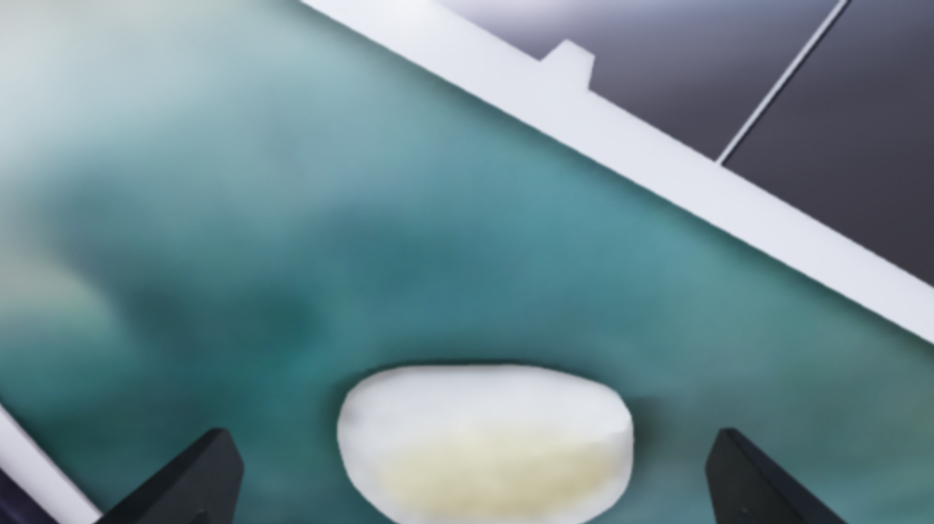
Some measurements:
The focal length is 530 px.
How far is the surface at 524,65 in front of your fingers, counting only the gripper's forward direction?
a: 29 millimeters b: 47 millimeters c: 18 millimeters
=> c
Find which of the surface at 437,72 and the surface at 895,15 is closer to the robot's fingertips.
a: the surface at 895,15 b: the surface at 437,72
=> b
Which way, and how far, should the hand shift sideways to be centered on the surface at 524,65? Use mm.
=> right 8 millimeters
